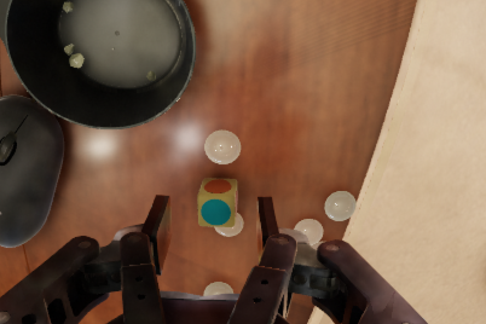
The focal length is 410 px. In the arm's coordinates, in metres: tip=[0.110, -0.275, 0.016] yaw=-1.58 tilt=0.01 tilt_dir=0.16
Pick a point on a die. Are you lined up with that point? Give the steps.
Die: at (221, 197)
Going straight down, the gripper lands at: (215, 200)
Offset right in the image: about 0.003 m
Offset up in the image: about 0.002 m
Image right, in the arm's axes = (cos(yaw), sin(yaw)) = (cos(-1.58), sin(-1.58)) = (-0.009, -1.000)
Image up, in the arm's axes = (-sin(yaw), cos(yaw)) = (1.000, -0.009)
Move = offset right * image right + offset up * image up = 0.003 * (-0.009, -1.000) + 0.002 * (1.000, -0.009) = (0.002, -0.003) m
Target = tip + move = (0.110, -0.275) + (0.002, -0.003) = (0.112, -0.278) m
Length of the move = sqrt(0.002^2 + (-0.003)^2) = 0.004 m
Lined up (within 0.02 m)? 0.004 < 0.02, so yes
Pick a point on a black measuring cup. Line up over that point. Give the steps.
Black measuring cup: at (122, 58)
Going straight down, the gripper lands at: (215, 200)
Offset right in the image: about -0.050 m
Offset up in the image: about 0.072 m
Image right, in the arm's axes = (cos(yaw), sin(yaw)) = (cos(-1.58), sin(-1.58)) = (-0.009, -1.000)
Image up, in the arm's axes = (-sin(yaw), cos(yaw)) = (1.000, -0.009)
Move = offset right * image right + offset up * image up = -0.050 * (-0.009, -1.000) + 0.072 * (1.000, -0.009) = (0.072, 0.049) m
Target = tip + move = (0.110, -0.275) + (0.072, 0.049) = (0.182, -0.226) m
Length of the move = sqrt(0.072^2 + 0.049^2) = 0.087 m
Lined up already (within 0.02 m)? 0.087 >= 0.02, so no
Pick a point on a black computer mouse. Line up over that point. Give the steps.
Black computer mouse: at (3, 138)
Going straight down, the gripper lands at: (215, 200)
Offset right in the image: about -0.116 m
Offset up in the image: about 0.033 m
Image right, in the arm's axes = (cos(yaw), sin(yaw)) = (cos(-1.58), sin(-1.58)) = (-0.009, -1.000)
Image up, in the arm's axes = (-sin(yaw), cos(yaw)) = (1.000, -0.009)
Move = offset right * image right + offset up * image up = -0.116 * (-0.009, -1.000) + 0.033 * (1.000, -0.009) = (0.034, 0.116) m
Target = tip + move = (0.110, -0.275) + (0.034, 0.116) = (0.144, -0.159) m
Length of the move = sqrt(0.034^2 + 0.116^2) = 0.121 m
Lined up already (within 0.02 m)? 0.121 >= 0.02, so no
